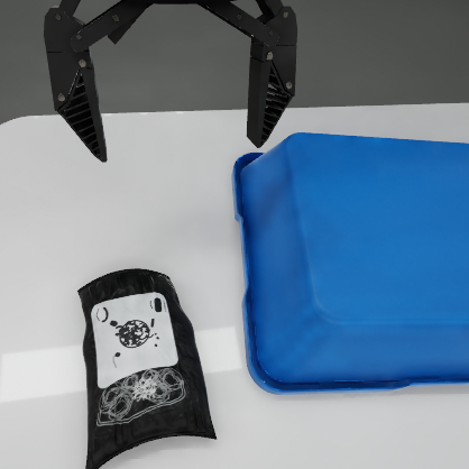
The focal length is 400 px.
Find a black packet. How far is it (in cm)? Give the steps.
Location: (162, 379)
Edge pixels: (112, 271), (146, 441)
Apparent size = √((146 − 112)² + (441 − 271)²) = 173 px
True size ≈ 12.7 cm
Depth = focal length × true size ÷ apparent size = 400 × 12.7 ÷ 173 = 29.4 cm
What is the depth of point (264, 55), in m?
0.24
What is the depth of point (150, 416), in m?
0.27
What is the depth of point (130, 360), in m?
0.28
